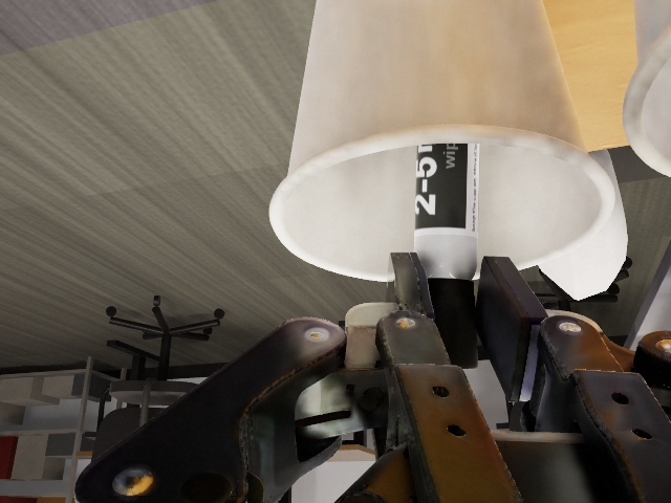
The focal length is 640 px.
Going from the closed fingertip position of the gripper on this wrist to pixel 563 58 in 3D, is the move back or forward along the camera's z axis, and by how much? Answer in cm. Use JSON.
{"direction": "forward", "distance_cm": 9.9}

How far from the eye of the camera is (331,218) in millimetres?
202

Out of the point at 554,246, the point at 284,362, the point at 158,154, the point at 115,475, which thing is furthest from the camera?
the point at 158,154

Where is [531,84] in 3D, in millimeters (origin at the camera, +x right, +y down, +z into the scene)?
(45, -38, 146)

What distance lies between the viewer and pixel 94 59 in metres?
1.599

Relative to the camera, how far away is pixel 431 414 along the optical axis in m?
0.095

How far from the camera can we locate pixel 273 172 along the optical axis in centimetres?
212.1

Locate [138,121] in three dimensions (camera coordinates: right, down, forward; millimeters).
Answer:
(-568, -377, 1850)

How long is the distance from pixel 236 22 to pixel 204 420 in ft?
4.917

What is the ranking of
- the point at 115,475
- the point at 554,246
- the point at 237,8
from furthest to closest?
the point at 237,8
the point at 554,246
the point at 115,475

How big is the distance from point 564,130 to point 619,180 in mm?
529

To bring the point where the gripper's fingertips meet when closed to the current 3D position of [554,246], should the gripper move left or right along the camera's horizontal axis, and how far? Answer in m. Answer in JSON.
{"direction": "right", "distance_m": 0.034}

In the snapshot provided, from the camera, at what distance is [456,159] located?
17.1 centimetres

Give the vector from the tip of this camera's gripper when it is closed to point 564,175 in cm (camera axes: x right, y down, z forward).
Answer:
(3.6, -3.1, 0.9)

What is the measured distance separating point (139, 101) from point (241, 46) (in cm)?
38.3

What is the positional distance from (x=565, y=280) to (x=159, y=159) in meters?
1.774

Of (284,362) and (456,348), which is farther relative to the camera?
(456,348)

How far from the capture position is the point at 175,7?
4.704 ft

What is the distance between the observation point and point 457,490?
3.20 inches

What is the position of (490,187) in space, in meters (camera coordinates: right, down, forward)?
(0.051, -0.021, 0.209)

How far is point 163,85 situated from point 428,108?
167.9 centimetres

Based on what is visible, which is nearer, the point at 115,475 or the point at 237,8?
the point at 115,475

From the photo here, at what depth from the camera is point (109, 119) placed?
1846mm

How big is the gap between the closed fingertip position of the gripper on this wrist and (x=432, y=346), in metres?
0.055

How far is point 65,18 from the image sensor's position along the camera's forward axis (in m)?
1.467

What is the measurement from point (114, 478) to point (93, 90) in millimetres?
1805
